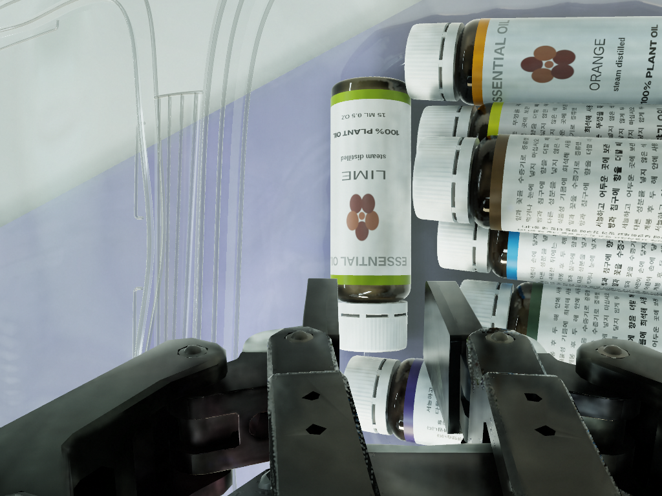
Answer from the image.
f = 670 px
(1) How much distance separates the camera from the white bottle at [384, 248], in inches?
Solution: approx. 7.3 in
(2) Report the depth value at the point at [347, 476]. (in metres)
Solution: approx. 0.074 m
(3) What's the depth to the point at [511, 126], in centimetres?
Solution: approx. 17.3 cm
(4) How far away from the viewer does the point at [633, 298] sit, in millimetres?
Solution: approx. 169 mm
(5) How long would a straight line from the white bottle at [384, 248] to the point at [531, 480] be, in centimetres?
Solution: approx. 11.5 cm
